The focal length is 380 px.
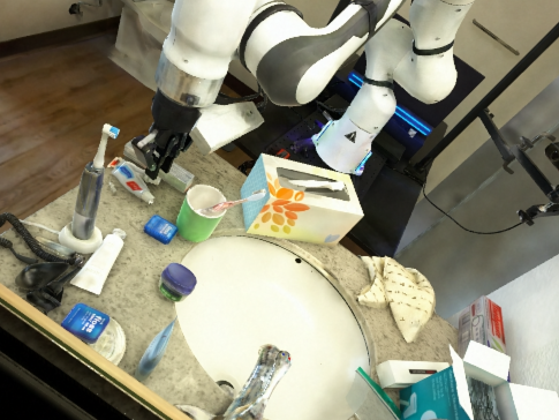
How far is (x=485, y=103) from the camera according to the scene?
3.938 feet

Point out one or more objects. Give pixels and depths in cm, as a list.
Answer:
- green mug [194,222]: 67.5 cm
- cream patterned cloth [403,286]: 84.3 cm
- electric toothbrush [81,219]: 56.6 cm
- small white box [386,373]: 70.8 cm
- purple capped small container [171,282]: 59.4 cm

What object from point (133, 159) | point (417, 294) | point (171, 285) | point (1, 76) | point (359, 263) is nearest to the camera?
point (171, 285)

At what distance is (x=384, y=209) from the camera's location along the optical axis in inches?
46.45

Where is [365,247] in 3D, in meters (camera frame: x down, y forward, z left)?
(0.101, 1.032, -0.233)

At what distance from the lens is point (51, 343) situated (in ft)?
1.449

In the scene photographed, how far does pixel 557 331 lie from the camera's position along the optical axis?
0.758 m

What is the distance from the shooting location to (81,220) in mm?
567

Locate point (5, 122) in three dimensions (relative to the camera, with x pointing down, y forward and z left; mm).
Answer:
(-387, 1714, 1220)

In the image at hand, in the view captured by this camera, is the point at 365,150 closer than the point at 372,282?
No

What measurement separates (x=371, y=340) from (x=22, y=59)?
2.214 m

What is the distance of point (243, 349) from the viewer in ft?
2.571

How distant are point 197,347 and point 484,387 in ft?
1.694

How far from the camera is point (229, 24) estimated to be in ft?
1.467

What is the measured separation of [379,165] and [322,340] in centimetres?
69.2

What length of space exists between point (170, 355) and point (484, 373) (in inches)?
20.37

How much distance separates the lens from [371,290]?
0.833 meters
